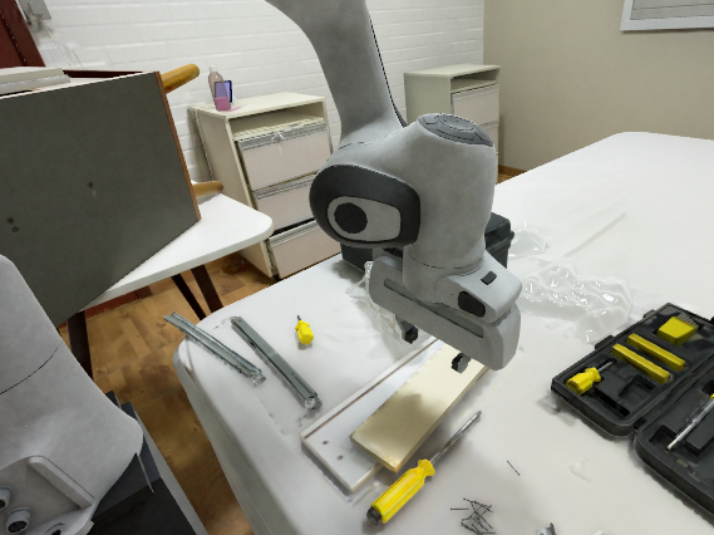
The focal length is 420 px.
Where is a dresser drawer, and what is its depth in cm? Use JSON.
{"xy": [293, 160], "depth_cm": 197.1}
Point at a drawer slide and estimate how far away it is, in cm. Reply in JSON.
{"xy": [295, 381], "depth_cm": 63.5}
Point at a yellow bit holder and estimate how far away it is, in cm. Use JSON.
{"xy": [650, 371], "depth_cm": 58.1}
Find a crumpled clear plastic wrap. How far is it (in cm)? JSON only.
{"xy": [547, 297], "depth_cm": 76.0}
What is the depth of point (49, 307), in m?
0.658
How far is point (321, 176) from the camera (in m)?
0.386
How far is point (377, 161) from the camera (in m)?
0.377
